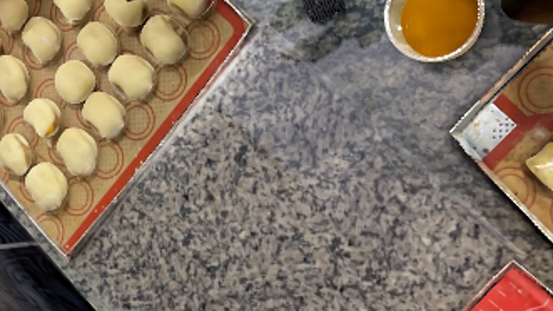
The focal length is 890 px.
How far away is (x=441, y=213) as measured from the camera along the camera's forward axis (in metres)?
0.899

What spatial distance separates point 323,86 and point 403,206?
0.495 feet

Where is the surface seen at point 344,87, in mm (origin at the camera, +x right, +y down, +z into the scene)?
(70, -70, 939)

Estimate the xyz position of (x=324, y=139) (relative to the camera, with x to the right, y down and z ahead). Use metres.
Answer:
(0.050, -0.017, 0.944)

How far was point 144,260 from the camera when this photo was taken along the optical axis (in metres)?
1.013

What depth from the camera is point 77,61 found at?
103.8 centimetres

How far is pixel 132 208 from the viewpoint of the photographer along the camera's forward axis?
3.351 ft

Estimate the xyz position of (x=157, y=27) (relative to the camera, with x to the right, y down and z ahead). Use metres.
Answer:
(-0.132, -0.142, 0.987)

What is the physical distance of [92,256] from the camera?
3.405ft

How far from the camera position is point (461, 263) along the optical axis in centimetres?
89.0

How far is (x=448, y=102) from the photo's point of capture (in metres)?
0.901

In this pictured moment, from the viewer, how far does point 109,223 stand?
3.385 ft

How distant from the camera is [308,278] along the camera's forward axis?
94.4 cm
